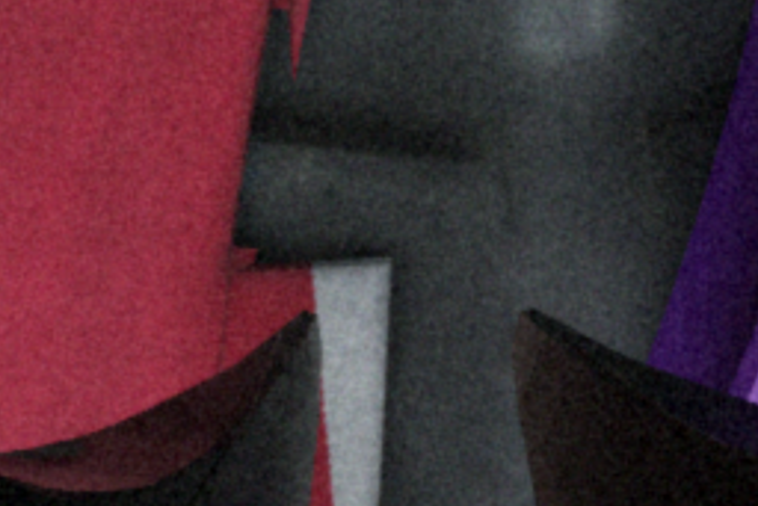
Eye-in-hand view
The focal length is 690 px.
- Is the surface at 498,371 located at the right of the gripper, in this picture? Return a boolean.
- True
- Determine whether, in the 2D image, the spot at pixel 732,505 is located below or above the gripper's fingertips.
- Below
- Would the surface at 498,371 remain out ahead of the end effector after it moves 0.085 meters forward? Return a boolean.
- False
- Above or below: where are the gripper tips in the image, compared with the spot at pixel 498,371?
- Above
